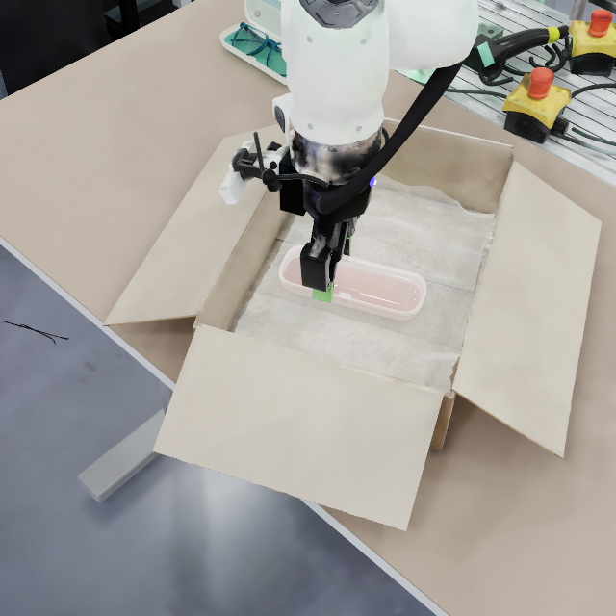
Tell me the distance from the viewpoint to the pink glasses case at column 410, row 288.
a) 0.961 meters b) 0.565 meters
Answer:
a
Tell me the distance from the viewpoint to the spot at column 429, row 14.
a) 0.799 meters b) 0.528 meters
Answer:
a
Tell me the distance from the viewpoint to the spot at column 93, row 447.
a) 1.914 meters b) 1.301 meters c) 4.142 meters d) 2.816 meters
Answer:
a
